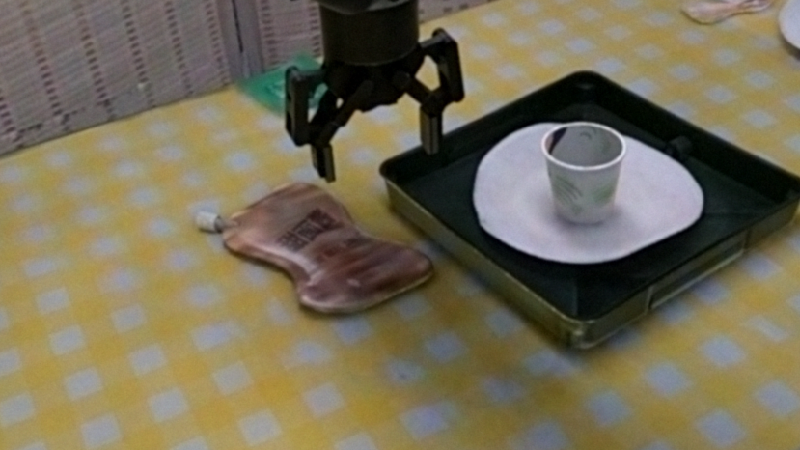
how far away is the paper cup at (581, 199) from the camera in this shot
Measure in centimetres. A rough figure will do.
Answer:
83 centimetres
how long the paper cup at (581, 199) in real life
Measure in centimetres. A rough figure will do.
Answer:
9 centimetres
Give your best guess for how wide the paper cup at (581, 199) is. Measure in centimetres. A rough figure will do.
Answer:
6 centimetres
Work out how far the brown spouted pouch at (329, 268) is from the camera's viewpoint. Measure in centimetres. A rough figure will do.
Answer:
83 centimetres
